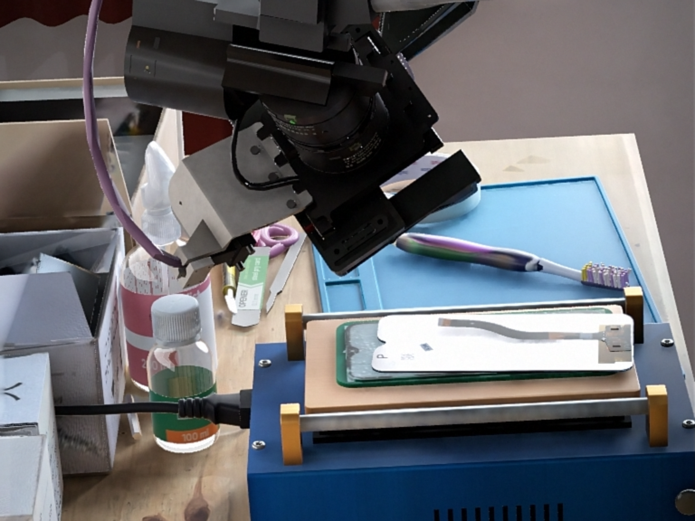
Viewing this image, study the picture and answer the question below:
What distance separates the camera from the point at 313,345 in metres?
1.52

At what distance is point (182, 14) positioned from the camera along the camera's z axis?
132.8 centimetres

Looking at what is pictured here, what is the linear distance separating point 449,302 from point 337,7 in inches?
22.41

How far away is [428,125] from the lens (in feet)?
4.64

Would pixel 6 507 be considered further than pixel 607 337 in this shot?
No

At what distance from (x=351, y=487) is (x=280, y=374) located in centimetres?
13.0

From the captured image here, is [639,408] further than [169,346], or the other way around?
[169,346]

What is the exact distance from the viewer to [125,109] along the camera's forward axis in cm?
197.8

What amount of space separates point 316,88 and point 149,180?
14.51 inches

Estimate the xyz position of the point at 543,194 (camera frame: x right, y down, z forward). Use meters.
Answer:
(0.157, -0.053, 1.987)

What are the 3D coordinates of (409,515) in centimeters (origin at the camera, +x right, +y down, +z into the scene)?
(3.6, 14.8, 144.7)

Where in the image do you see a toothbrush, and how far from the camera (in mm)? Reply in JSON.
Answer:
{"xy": [442, 249], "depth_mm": 1872}

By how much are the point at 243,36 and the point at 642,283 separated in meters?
0.58

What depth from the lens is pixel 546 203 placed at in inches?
77.53

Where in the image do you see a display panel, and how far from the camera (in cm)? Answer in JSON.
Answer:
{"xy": [481, 344], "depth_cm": 149.6}

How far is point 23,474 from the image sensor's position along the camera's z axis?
1.43m

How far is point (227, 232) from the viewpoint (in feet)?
4.59

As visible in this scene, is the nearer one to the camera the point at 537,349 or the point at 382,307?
the point at 537,349

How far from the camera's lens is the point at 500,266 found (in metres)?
1.85
